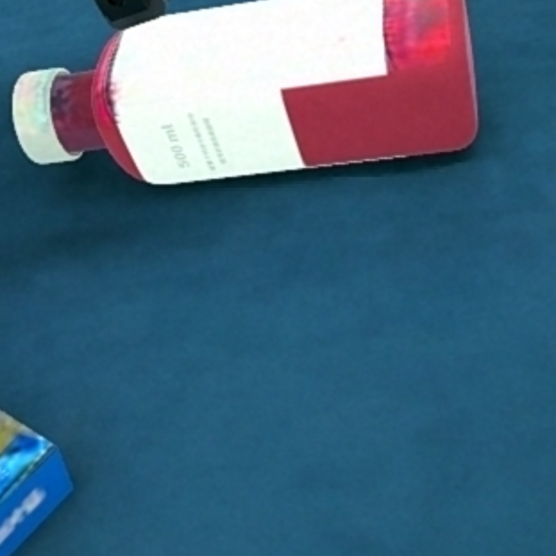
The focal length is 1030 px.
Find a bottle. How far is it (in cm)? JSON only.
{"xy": [322, 77], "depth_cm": 38.2}
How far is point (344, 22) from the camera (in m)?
0.390
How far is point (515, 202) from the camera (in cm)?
38.2
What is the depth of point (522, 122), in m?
0.416
